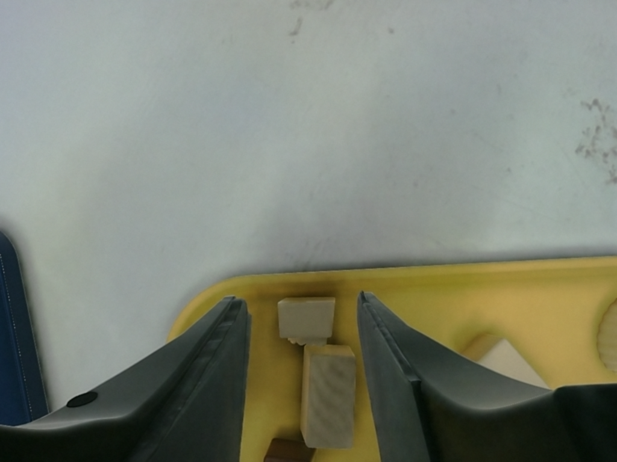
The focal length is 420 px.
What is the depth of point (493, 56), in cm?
18.8
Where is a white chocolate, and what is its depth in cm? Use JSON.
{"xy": [320, 412], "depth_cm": 15.8}
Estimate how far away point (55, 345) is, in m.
0.182
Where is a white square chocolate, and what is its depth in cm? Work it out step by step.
Position in the image: (300, 313)
Endpoints: (279, 322), (333, 322)
Apparent size = 333 - 279 = 54 px
Physical size ≈ 2.0 cm
Distance = focal length * physical size / apparent size = 420 * 2.0 / 54 = 15.6 cm
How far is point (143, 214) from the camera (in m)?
0.186
